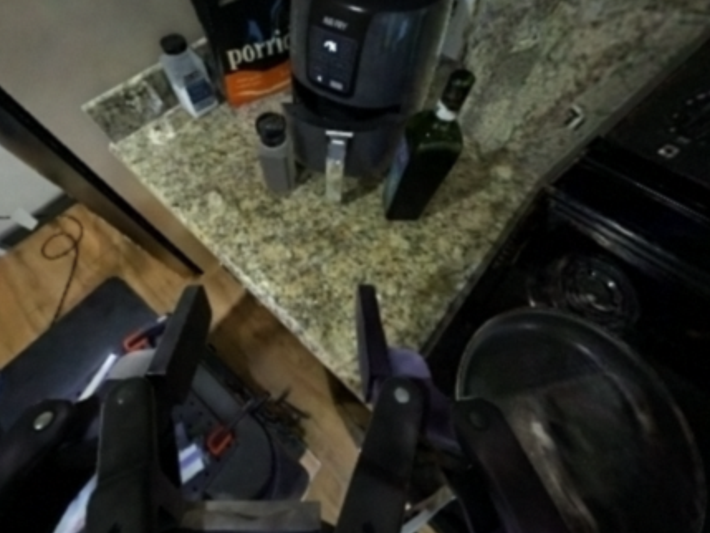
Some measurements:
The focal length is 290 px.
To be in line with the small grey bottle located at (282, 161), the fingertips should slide 2 inches to the left.
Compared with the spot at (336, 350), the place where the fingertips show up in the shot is higher.
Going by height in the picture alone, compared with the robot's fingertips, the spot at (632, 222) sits higher.
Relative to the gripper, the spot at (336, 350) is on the right.
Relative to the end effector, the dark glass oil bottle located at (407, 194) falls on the right.
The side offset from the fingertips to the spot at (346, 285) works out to 3 inches to the right.
